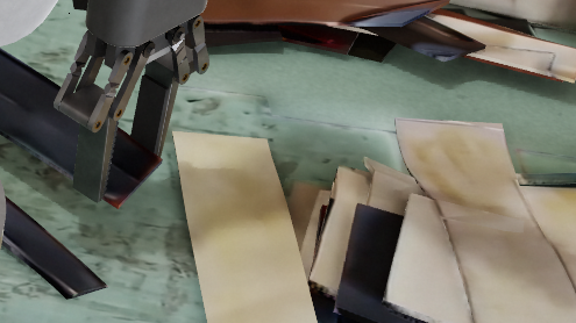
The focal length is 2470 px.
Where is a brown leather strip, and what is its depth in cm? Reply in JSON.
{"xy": [315, 4], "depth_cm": 177.2}
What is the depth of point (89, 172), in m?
1.52
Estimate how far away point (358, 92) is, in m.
1.73
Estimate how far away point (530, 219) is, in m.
1.60
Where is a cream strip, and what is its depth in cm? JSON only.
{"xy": [517, 294], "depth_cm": 152.3}
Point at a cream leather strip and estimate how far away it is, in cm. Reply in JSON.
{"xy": [262, 244], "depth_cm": 154.7}
